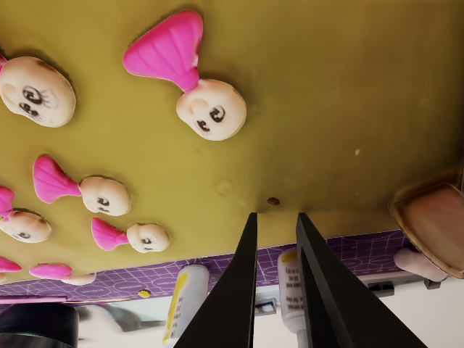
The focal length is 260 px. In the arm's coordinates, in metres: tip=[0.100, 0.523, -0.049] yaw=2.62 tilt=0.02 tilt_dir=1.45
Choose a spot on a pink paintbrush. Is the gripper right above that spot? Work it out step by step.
Pink paintbrush: at (42, 298)
Spot straight below the gripper: (275, 208)
Gap right in the image ≈ -0.196 m
Gap up in the image ≈ -0.130 m
Image right, in the arm's axes = (cos(yaw), sin(yaw)) = (cos(2.62), sin(2.62)) = (-0.867, 0.498)
Image up, in the arm's axes = (-sin(yaw), cos(yaw)) = (-0.498, -0.867)
Move = gap right · image right + gap up · image up = -0.196 · (-0.867, 0.498) + (-0.130) · (-0.498, -0.867) = (0.235, 0.015) m
New position = tip + move = (0.100, 0.523) + (0.235, 0.015) = (0.335, 0.538) m
Length of the move = √(0.235² + 0.015²) = 0.235 m
Lined up (within 0.02 m)? 0.235 ≥ 0.02, so no
